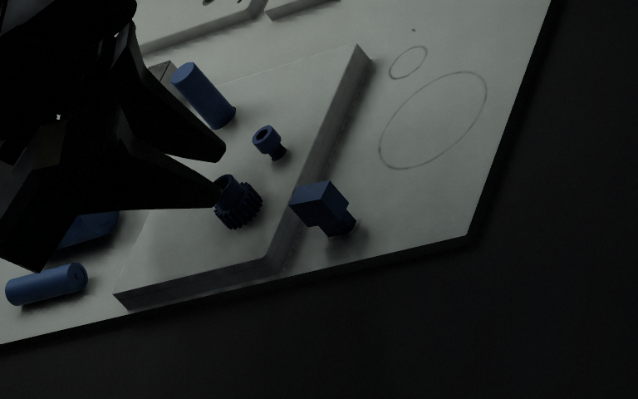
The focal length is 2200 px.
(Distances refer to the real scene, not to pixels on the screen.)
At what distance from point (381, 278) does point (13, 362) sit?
252 millimetres

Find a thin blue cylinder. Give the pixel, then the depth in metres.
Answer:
(41,283), 1.170 metres

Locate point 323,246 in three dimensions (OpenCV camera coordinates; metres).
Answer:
(0.002, 0.022, 1.052)

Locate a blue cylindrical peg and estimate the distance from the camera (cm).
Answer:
[203, 86], 115.4 cm

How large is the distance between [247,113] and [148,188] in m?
0.128

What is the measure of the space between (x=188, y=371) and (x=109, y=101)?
0.453 feet

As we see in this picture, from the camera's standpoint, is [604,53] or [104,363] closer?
[604,53]

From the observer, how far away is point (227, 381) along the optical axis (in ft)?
3.391

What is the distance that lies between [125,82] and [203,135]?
1.83 inches

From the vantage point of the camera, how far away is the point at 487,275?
0.967 metres

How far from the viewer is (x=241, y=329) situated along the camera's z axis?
1057 millimetres

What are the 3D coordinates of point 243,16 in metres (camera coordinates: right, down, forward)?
(-0.043, -0.105, 1.263)

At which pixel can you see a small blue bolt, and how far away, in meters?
(265, 135), 1.107 meters

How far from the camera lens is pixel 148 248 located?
1.124 meters

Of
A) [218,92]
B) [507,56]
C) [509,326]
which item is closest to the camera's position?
[509,326]

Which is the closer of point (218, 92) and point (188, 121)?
point (188, 121)

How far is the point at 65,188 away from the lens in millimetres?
967

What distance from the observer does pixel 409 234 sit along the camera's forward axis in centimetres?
101.4

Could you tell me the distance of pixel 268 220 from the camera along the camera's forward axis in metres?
1.071

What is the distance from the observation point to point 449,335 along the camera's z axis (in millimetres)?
953
